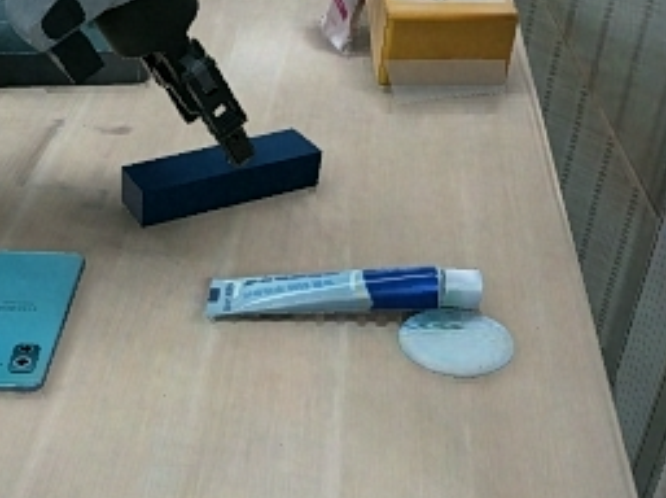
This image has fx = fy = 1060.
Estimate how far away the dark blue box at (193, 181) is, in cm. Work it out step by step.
Real span ~ 17.1 cm
Endpoints: (122, 199), (321, 151)
Span in pixels = sqrt((321 - 122)**2 + (199 - 151)**2) = 205 px
Depth = focal length * real span / span in pixels = 1060 * 17.1 / 205 = 88.4 cm
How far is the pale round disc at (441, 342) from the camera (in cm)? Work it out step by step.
Real span ~ 7.7 cm
Endpoints: (399, 342), (512, 342)
Span in pixels = 512 - 399 = 113 px
Depth = focal length * real span / span in pixels = 1060 * 7.7 / 113 = 72.2 cm
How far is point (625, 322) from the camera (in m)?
1.721
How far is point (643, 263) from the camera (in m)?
1.653
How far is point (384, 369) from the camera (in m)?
0.700
